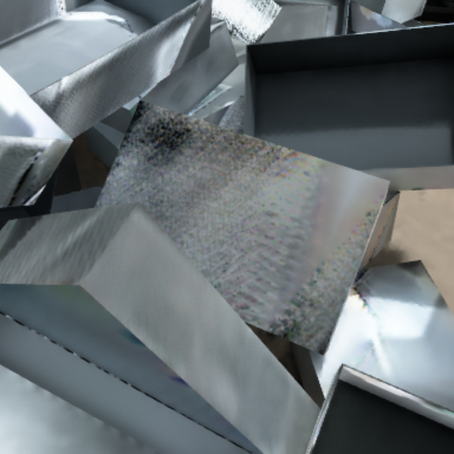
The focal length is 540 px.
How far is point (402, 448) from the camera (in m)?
0.35
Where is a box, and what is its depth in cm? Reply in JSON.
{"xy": [162, 320], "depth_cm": 26.2}
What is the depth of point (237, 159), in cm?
39.7
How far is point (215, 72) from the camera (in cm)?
51.0
